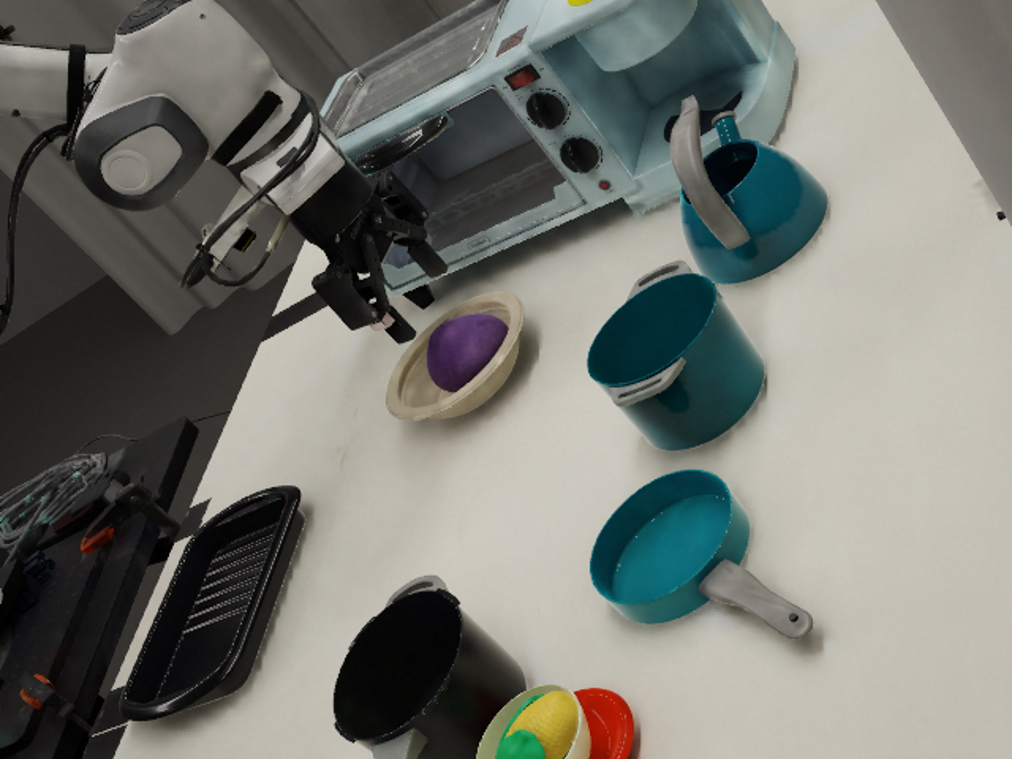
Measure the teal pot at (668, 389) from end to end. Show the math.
True size ≈ 10.9 cm
Endpoints: (619, 410), (732, 312)
Apparent size = sqrt((732 - 619)^2 + (410 - 312)^2) = 150 px
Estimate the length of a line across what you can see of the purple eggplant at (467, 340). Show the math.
True size ≈ 8.3 cm
Endpoints: (431, 377), (493, 315)
Apparent size = sqrt((493 - 431)^2 + (377 - 315)^2) = 88 px
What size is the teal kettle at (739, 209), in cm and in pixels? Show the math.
True size ≈ 12.9 cm
Endpoints: (670, 157), (796, 253)
Apparent size = sqrt((796 - 670)^2 + (253 - 157)^2) = 158 px
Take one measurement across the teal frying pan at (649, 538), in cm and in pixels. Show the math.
True size ≈ 9.3 cm
Endpoints: (630, 619), (747, 546)
Apparent size = sqrt((747 - 630)^2 + (619 - 546)^2) = 138 px
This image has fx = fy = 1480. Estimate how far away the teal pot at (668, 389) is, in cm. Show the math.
Depth = focal length * true size / apparent size = 1480 * 10.9 / 150 = 107.5 cm
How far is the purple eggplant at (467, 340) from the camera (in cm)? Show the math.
Depth = focal length * true size / apparent size = 1480 * 8.3 / 88 = 139.6 cm
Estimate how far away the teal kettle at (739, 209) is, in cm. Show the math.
Depth = focal length * true size / apparent size = 1480 * 12.9 / 158 = 120.8 cm
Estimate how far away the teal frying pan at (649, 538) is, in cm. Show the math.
Depth = focal length * true size / apparent size = 1480 * 9.3 / 138 = 99.7 cm
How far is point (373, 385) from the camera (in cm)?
150.4
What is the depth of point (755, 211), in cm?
117.8
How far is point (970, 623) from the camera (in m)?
0.830
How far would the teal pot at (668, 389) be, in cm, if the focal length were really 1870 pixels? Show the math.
Depth = focal length * true size / apparent size = 1870 * 10.9 / 150 = 135.9 cm
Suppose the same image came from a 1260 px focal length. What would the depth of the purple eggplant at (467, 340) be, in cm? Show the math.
Depth = focal length * true size / apparent size = 1260 * 8.3 / 88 = 118.8 cm
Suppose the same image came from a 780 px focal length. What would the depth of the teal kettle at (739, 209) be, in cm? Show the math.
Depth = focal length * true size / apparent size = 780 * 12.9 / 158 = 63.7 cm
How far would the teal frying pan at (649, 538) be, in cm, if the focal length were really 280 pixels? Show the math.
Depth = focal length * true size / apparent size = 280 * 9.3 / 138 = 18.9 cm
